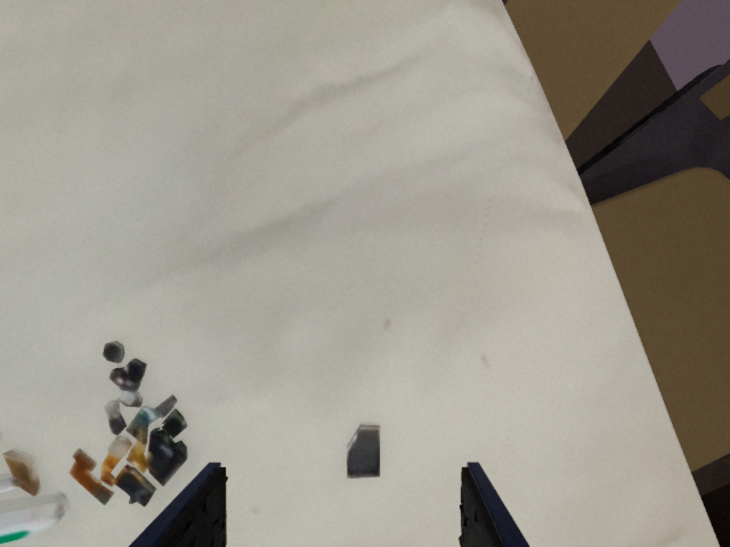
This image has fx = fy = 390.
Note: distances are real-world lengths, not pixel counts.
Quick check: how far is pixel (375, 463) from pixel (623, 154)? Don't use digits.

six hundred fifty-one millimetres

At what distance from the camera does the small dark grey block at (358, 446) appear? Don't use digits.

one hundred ninety millimetres

Can you measure pixel (2, 479) to the small dark grey block at (358, 446)? Don't use digits.

one hundred seventy-three millimetres

Guess how far pixel (136, 478) is from the lens. Don't use digits.

one hundred ninety-five millimetres

Of pixel (149, 422) and pixel (694, 119), which one is farther from the camera?

pixel (694, 119)

Compare the depth of pixel (623, 154) and pixel (140, 451). Which is farther?

pixel (623, 154)

does the camera sit more than 400 millimetres from pixel (375, 463)

no

What distance separates pixel (2, 479) from the camera? Don't use digits.

one hundred ninety-seven millimetres

